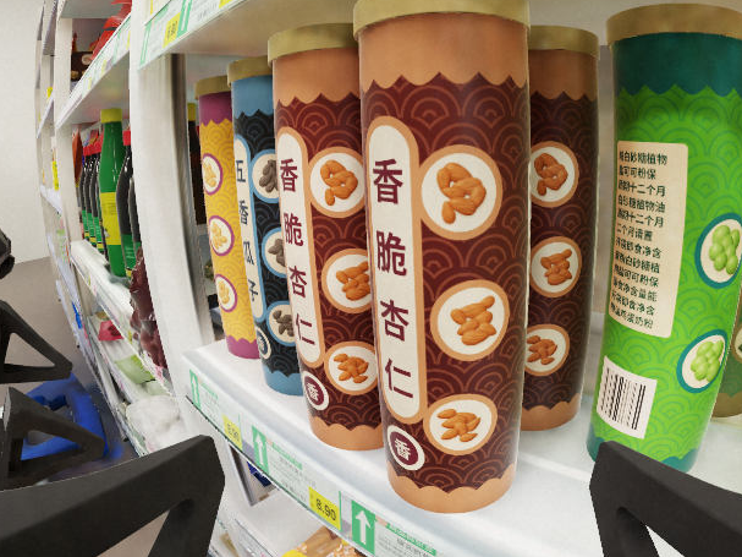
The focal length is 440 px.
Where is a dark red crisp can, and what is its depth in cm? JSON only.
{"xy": [440, 419], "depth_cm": 16.2}
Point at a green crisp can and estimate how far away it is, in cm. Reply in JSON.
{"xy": [666, 255], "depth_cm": 15.8}
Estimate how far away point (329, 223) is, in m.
0.196
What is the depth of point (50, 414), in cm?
16.7
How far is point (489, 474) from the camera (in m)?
0.172
